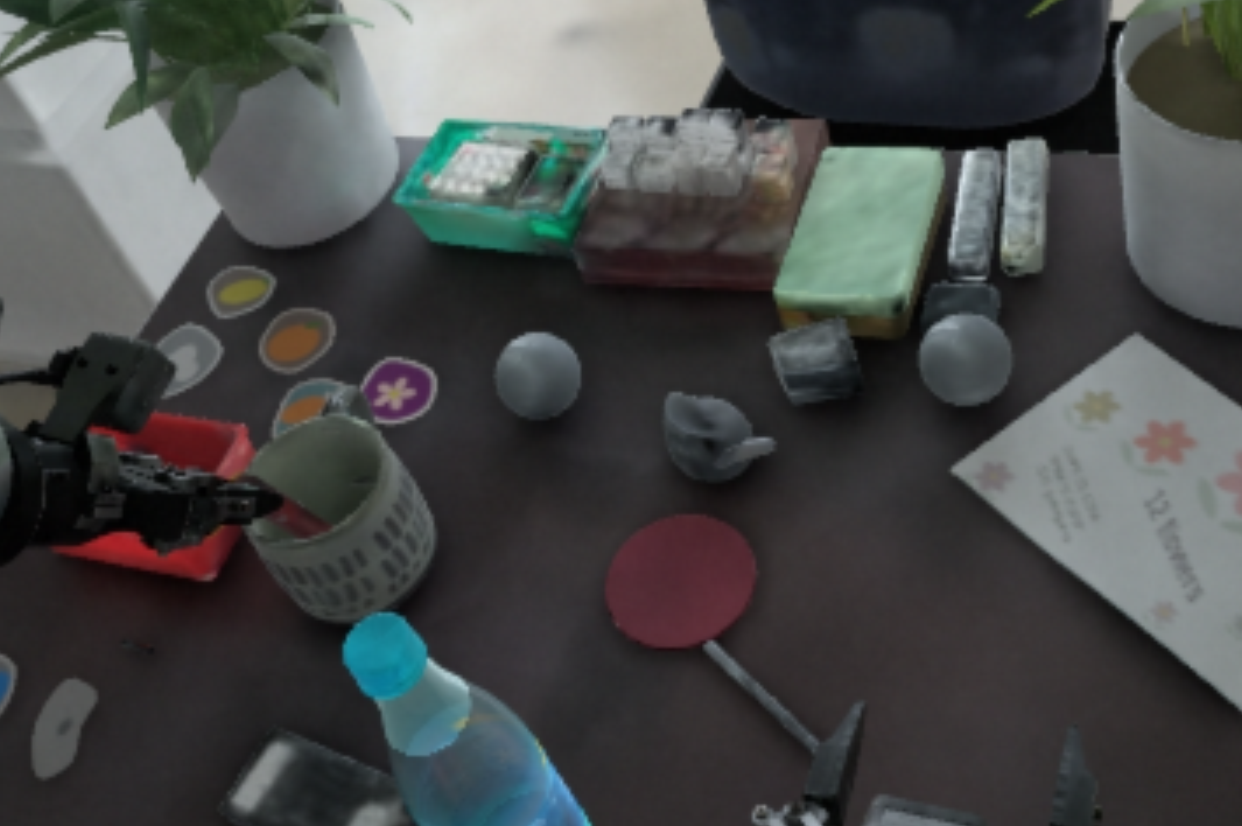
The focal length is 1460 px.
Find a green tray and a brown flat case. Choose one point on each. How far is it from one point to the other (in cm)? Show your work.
Green tray: pixel (425, 173), depth ≈ 112.1 cm
Brown flat case: pixel (645, 236), depth ≈ 102.0 cm
Gap in the image plane ≈ 17.7 cm
Depth gap = 112.1 - 102.0 = 10.1 cm
Distance = √(gap in the image plane² + depth gap²) = √(17.7² + 10.1²) = 20.4 cm
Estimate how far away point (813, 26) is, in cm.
138.1
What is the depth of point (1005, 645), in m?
0.787
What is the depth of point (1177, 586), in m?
0.778
